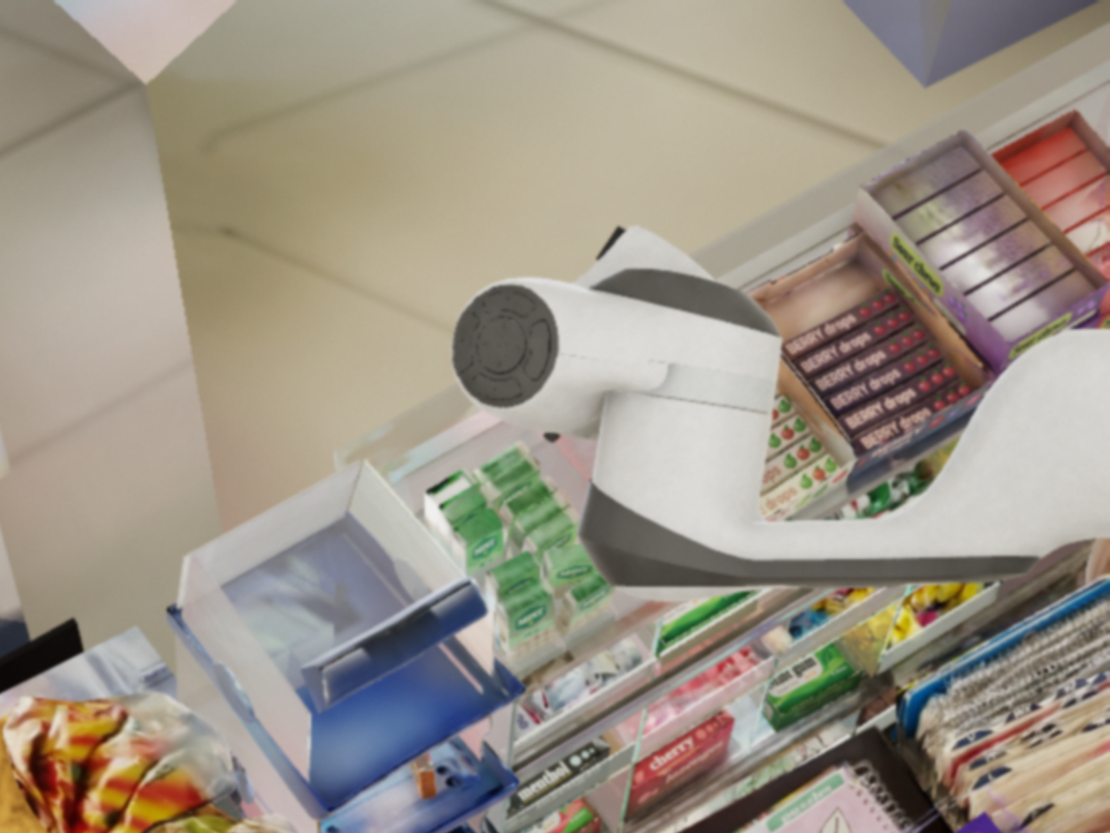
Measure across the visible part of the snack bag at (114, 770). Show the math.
Physical size: about 13.6 cm
Endpoints: (29, 806), (215, 729)
Size in pixels = sqrt((215 - 29)^2 + (806 - 729)^2) = 201 px
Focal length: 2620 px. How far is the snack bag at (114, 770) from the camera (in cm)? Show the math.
Distance from the camera = focal length * physical size / size in pixels = 2620 * 13.6 / 201 = 177.3 cm
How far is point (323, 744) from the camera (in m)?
1.718
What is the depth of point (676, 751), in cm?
215.6
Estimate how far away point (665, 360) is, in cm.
144.7
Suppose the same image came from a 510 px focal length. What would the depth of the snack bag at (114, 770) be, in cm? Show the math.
Distance from the camera = focal length * physical size / size in pixels = 510 * 13.6 / 201 = 34.5 cm
